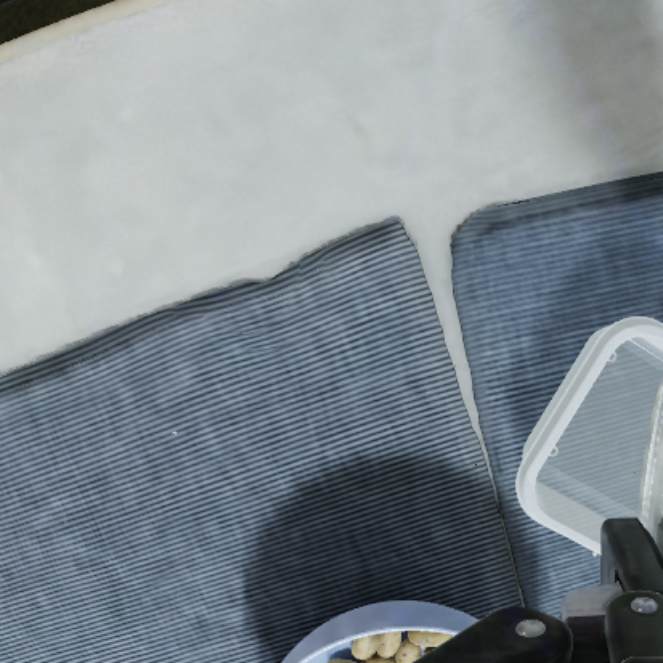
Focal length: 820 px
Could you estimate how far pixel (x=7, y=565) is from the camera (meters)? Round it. 0.41
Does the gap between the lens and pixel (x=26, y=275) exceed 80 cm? No.
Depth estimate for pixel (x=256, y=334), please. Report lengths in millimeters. 383
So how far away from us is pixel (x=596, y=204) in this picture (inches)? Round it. 14
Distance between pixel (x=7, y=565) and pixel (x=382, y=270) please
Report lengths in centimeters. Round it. 25
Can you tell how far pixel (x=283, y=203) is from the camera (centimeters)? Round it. 38
